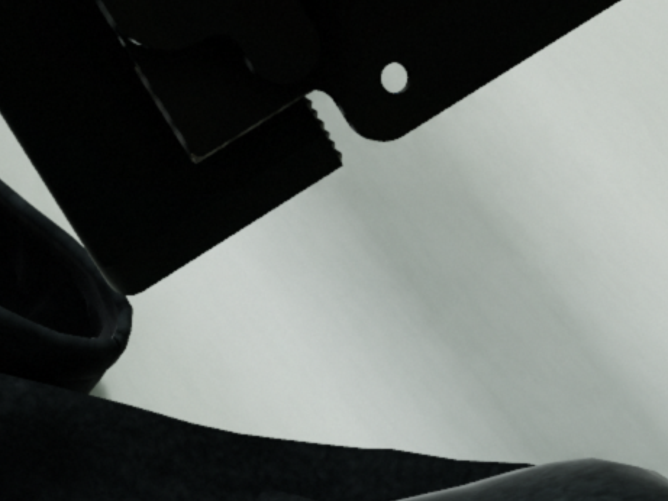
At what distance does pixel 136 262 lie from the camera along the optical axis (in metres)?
0.393

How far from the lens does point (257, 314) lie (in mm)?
812

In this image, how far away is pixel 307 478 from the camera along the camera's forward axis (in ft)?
2.261

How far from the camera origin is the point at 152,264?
1.294 ft

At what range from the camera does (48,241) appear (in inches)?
28.41

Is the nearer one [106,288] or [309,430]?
[106,288]

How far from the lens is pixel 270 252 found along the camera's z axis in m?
0.833

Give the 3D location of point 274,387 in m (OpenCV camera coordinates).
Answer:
(-0.010, 0.023, 0.789)

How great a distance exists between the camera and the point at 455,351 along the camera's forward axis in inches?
31.47

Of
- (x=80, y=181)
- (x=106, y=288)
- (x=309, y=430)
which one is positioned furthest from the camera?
(x=309, y=430)

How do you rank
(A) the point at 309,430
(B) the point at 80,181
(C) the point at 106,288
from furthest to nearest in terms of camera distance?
(A) the point at 309,430
(C) the point at 106,288
(B) the point at 80,181

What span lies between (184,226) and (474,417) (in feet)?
1.275

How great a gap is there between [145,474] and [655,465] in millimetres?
106

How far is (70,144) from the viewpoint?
392 mm

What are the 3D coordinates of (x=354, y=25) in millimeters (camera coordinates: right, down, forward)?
(2, -18, 374)

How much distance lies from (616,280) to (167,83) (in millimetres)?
454

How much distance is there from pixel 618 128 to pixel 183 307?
0.107m

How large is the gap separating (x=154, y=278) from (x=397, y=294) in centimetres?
42.3

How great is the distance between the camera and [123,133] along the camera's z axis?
0.392 meters

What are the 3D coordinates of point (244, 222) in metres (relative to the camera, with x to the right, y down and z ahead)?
(-0.008, -0.002, 0.396)

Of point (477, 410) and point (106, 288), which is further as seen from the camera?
point (477, 410)
